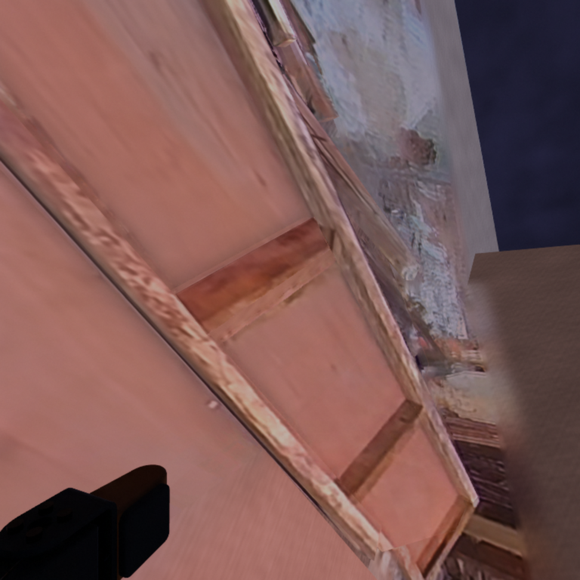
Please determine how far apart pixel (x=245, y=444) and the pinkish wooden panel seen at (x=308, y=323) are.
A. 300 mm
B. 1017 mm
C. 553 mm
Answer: A
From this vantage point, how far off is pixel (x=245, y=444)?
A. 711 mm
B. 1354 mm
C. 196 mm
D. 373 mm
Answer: A
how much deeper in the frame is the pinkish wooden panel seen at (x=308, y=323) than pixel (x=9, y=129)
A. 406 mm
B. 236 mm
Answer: A
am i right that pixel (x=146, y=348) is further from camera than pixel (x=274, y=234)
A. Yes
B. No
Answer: B
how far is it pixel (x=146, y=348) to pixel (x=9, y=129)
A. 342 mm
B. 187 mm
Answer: A
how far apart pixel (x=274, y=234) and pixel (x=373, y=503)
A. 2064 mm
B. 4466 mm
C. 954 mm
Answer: C
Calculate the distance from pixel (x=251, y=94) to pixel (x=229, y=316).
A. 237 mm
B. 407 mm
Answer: B
